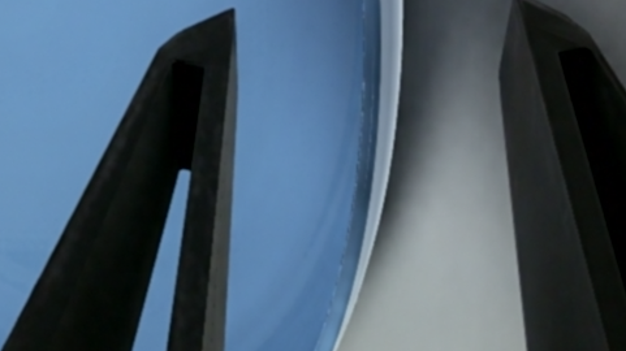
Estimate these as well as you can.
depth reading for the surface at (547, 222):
10.3 cm
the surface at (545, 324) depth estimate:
10.2 cm
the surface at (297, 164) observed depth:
17.2 cm
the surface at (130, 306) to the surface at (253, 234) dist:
7.6 cm
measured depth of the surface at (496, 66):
15.2 cm
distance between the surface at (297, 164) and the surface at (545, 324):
7.5 cm
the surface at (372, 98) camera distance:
12.7 cm
